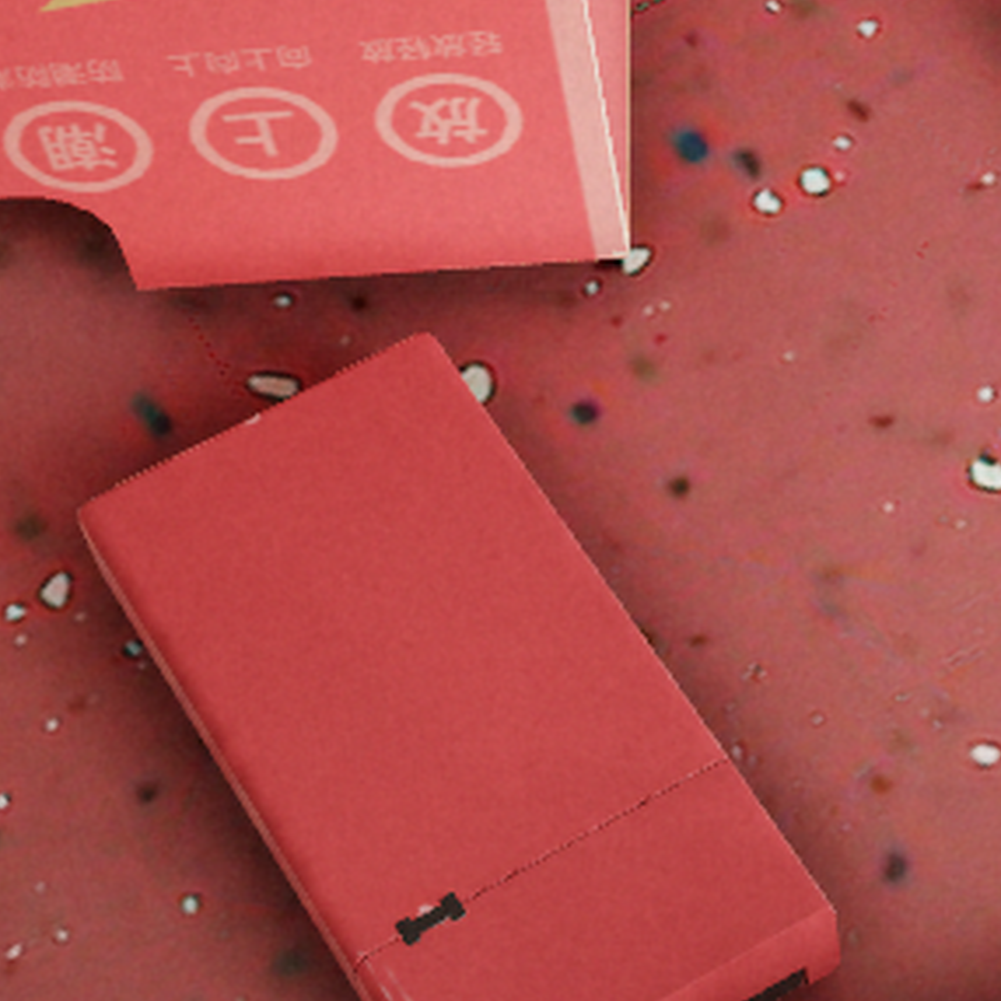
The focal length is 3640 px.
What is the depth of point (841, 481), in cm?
32.0
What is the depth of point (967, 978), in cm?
29.5
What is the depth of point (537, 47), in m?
0.305
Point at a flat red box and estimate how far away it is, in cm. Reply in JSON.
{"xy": [481, 866], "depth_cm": 28.9}
